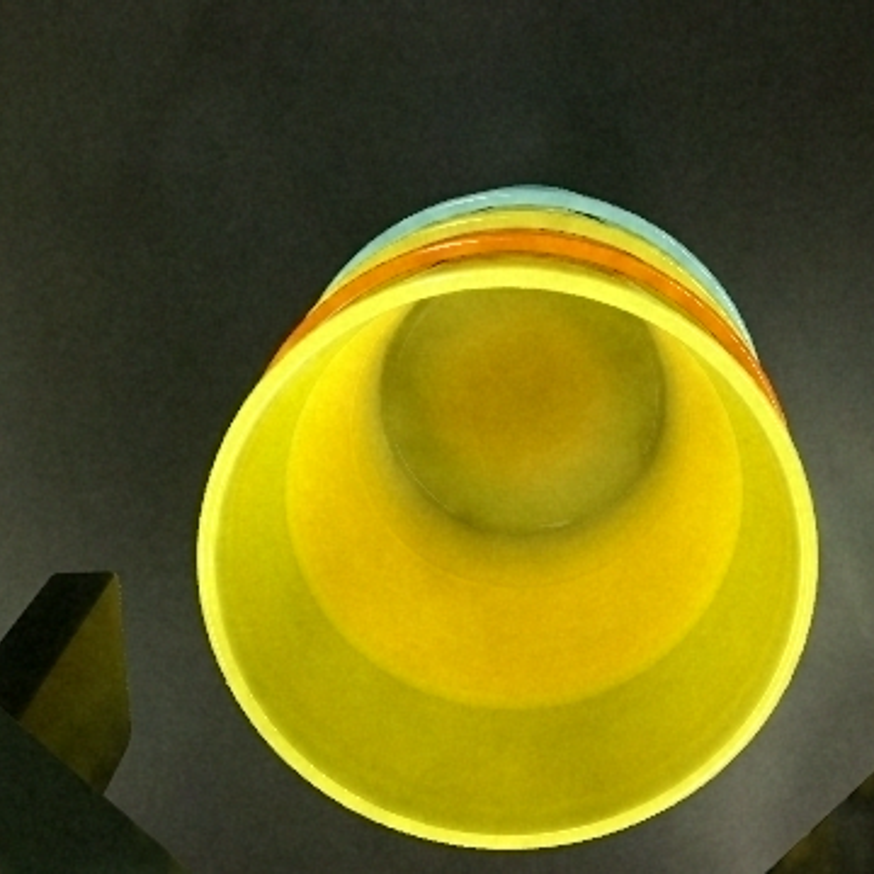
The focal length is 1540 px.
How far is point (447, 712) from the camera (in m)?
0.225
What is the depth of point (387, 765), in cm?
21.0
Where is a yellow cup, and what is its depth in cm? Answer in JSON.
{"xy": [396, 552], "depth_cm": 25.4}
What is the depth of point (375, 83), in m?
0.316
